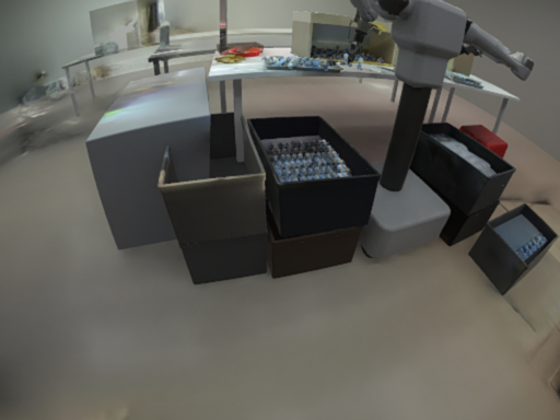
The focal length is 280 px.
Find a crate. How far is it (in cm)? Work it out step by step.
Position in the image: (243, 261)
Edge pixels: (187, 265), (266, 251)
Size in pixels = sqrt((266 - 187)^2 + (265 - 251)^2) = 80 px
Actual size: about 33.0 cm
Depth = focal length * actual size / size in pixels = 280 * 33.0 / 80 = 115.5 cm
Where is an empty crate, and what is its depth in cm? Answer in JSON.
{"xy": [233, 212], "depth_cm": 92.9}
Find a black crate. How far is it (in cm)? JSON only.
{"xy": [459, 176], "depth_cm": 120.9}
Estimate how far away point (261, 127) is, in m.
1.365
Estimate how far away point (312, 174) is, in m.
1.123
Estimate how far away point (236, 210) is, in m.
0.926
